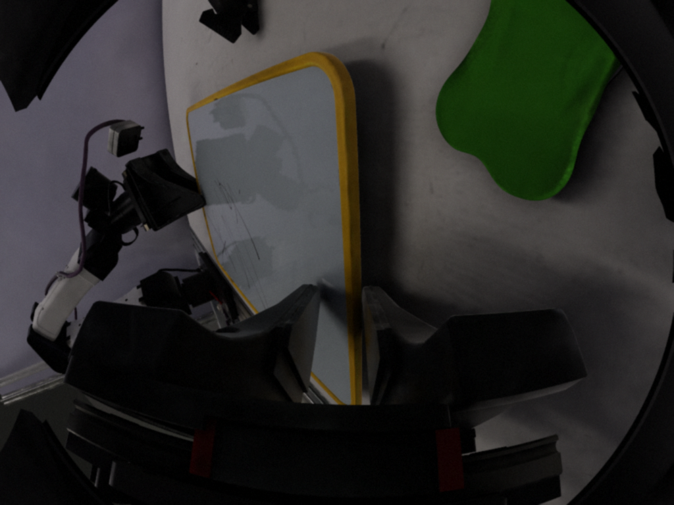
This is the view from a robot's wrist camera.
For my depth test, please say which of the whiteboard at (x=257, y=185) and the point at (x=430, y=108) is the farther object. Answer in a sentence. The whiteboard at (x=257, y=185) is further away.
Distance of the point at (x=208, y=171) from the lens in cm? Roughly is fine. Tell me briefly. Looks like 27 centimetres.
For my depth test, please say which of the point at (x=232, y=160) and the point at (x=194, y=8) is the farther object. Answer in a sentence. That would be the point at (x=194, y=8).
